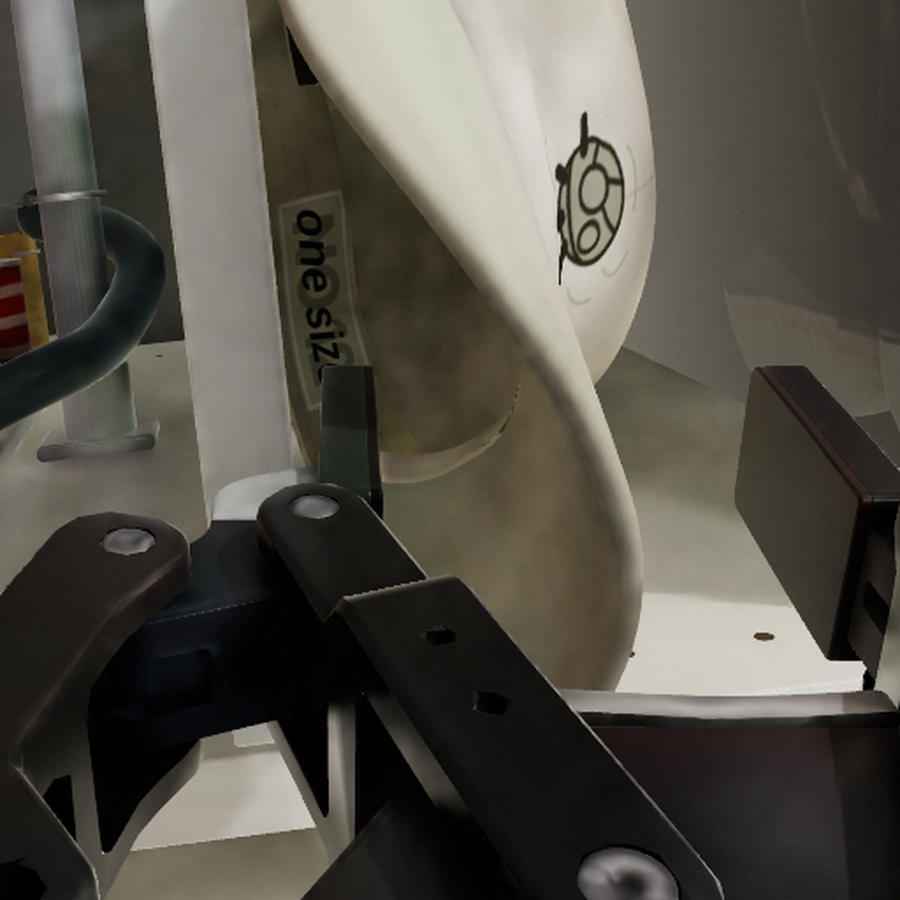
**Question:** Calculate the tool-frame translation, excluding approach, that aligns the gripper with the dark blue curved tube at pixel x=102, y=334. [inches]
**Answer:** It's 4.6 in to the left and 3.7 in down in the gripper's frame.

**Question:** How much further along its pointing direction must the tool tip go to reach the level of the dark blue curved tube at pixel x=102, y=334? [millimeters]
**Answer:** 279 mm or so.

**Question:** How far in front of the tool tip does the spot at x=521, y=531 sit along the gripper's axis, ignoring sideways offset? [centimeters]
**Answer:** 2.3 cm in the pointing direction.

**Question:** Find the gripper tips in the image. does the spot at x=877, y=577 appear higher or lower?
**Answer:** The spot at x=877, y=577 is lower in the image.

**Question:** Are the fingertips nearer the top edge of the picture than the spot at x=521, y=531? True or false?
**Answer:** True.

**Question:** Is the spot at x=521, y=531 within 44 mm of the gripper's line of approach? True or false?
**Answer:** true

